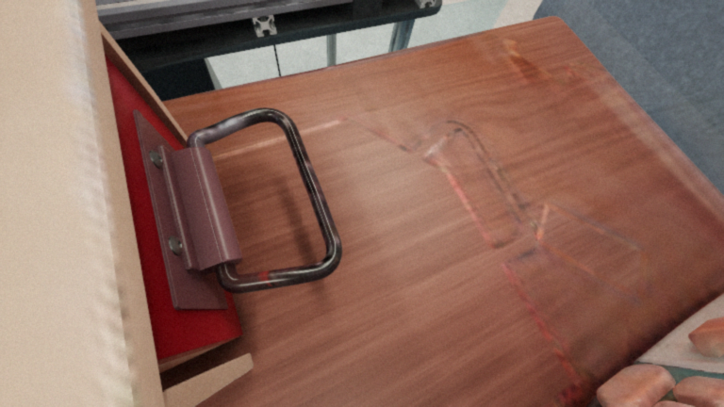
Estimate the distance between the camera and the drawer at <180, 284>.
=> ~9.0 cm
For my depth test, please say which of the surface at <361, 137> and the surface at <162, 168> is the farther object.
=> the surface at <361, 137>
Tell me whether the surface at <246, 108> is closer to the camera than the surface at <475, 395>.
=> no
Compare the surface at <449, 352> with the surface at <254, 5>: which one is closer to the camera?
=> the surface at <449, 352>
